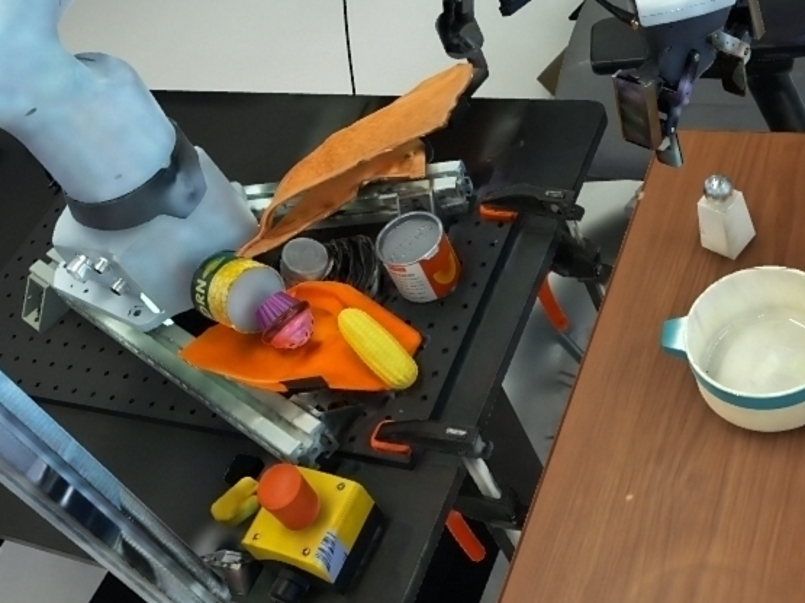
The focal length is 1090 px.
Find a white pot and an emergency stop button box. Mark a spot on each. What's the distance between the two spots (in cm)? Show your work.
White pot: at (772, 344), depth ≈ 89.3 cm
Emergency stop button box: at (322, 548), depth ≈ 82.7 cm
Offset across the image ≈ 38.7 cm
Depth offset = 89.3 − 82.7 = 6.6 cm
Total distance = √(offset across the image² + depth offset²) = √(38.7² + 6.6²) = 39.3 cm
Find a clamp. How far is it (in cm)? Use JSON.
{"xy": [570, 248], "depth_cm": 107.2}
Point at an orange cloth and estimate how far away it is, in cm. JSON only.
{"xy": [386, 145], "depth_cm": 106.8}
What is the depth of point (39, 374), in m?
1.11
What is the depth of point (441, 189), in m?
1.07
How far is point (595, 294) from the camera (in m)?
1.12
